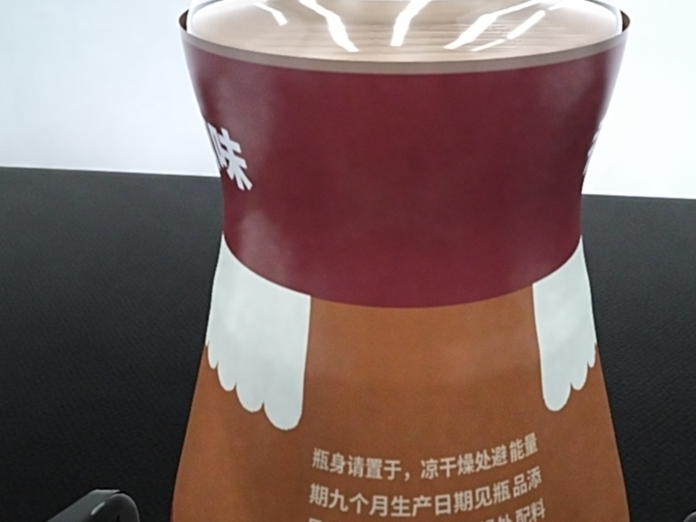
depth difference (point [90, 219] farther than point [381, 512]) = 30.1cm
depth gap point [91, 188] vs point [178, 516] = 31.7cm
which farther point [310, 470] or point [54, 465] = Point [54, 465]
